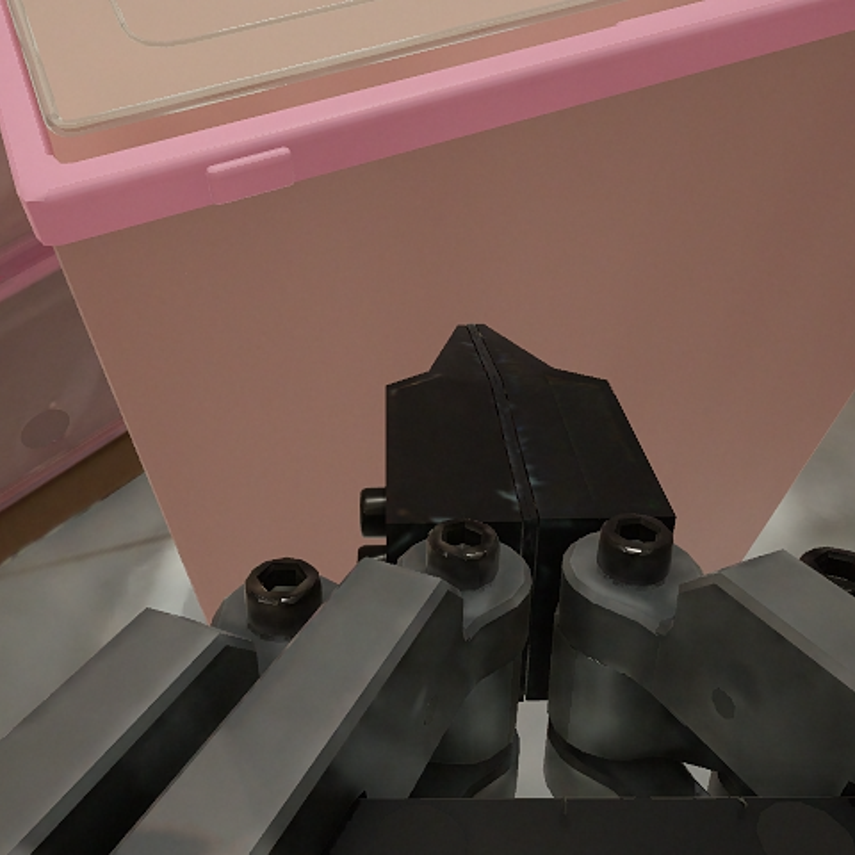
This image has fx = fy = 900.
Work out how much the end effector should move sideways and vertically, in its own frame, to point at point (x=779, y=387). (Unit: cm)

Shift 9.6 cm to the right and 5.7 cm down.

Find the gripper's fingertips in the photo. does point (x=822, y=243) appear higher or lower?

Point (x=822, y=243) is higher in the photo.

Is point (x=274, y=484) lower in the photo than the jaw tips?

Yes.

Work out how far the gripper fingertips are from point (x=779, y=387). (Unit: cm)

Roughly 15.0 cm.

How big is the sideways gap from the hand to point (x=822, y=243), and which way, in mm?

Around 84 mm to the right.

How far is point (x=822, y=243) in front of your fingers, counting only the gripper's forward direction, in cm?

Looks like 7.1 cm.

